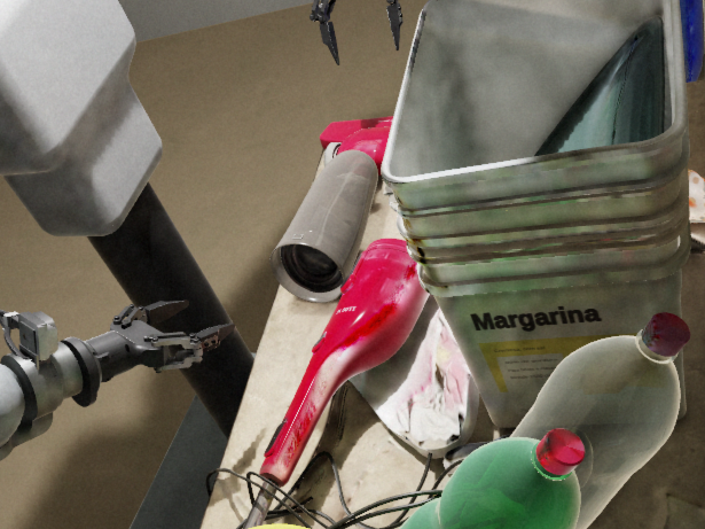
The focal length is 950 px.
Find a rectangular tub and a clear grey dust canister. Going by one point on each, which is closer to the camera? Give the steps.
Rectangular tub: pixel (448, 132), depth ≈ 100.8 cm
Clear grey dust canister: pixel (349, 205), depth ≈ 127.4 cm
Comparison: 100.8 < 127.4
Closer to the camera: rectangular tub
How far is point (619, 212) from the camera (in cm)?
76.6
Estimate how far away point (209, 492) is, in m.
1.182
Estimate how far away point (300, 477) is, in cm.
110.5
